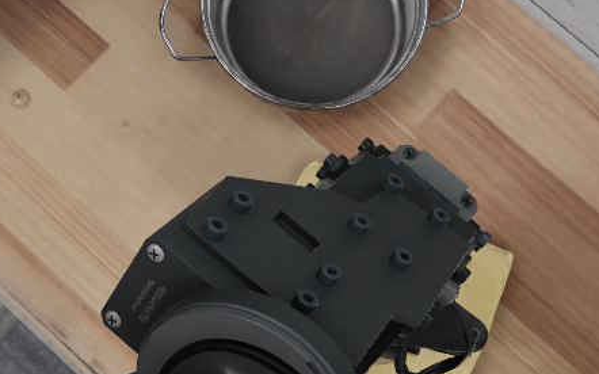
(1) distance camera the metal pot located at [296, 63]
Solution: Its depth is about 49.5 centimetres.
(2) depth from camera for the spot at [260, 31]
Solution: Roughly 49.8 centimetres from the viewpoint.
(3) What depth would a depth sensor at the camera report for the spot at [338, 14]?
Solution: 50.1 centimetres, roughly.
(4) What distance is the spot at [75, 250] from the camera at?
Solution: The camera is 47.5 centimetres from the spot at [75, 250].
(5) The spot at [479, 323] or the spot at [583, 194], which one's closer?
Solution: That's the spot at [479, 323].
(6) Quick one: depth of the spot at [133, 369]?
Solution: Around 46.4 centimetres.
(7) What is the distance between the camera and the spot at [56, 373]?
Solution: 104.8 centimetres or so.
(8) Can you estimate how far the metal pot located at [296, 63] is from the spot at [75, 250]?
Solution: About 13.0 centimetres, straight-line.
